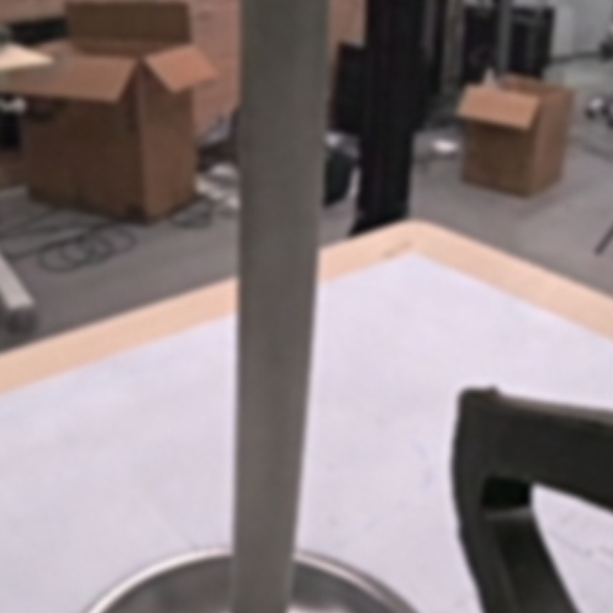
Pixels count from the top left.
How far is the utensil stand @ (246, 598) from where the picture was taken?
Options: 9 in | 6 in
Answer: 9 in
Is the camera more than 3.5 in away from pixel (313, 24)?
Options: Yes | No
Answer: Yes
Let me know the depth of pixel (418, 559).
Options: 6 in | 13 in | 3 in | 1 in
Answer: 13 in
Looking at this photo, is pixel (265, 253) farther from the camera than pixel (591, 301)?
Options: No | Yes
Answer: No
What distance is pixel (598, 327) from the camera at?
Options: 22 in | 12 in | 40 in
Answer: 22 in
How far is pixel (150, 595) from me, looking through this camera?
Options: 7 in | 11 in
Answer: 11 in
